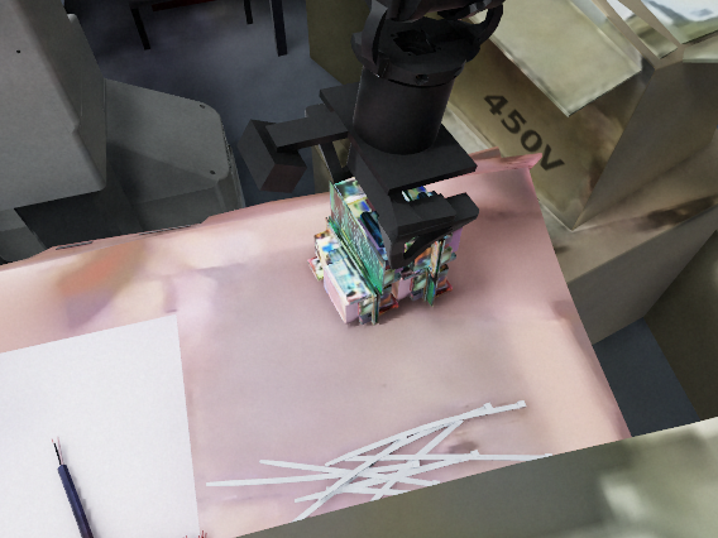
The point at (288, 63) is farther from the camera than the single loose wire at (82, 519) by fifty-three inches.
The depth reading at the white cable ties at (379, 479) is nineteen inches.
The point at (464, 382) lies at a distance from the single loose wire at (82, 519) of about twelve inches.
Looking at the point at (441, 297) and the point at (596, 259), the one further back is the point at (596, 259).
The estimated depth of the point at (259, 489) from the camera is nineteen inches.
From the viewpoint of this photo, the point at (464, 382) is twenty inches away.
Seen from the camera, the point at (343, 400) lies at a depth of twenty inches.
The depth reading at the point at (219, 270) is twenty-two inches.
